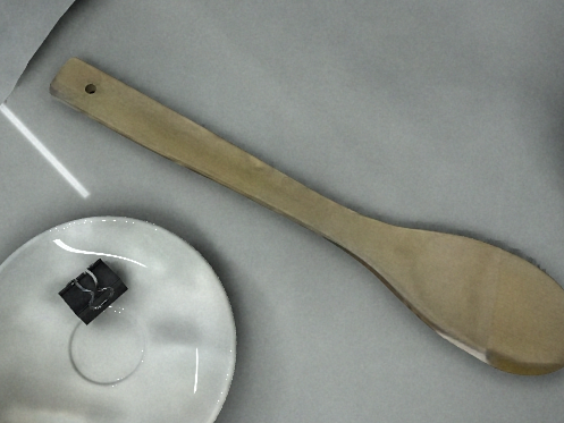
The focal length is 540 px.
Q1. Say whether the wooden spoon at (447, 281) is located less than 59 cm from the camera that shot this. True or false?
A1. True.

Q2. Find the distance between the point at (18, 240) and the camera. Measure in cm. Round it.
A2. About 26 cm.

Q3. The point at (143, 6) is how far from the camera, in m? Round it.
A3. About 0.31 m.

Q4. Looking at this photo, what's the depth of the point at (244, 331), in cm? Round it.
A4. About 27 cm.

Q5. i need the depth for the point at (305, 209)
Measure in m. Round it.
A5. About 0.28 m.

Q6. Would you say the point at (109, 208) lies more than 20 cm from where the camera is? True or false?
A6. True.

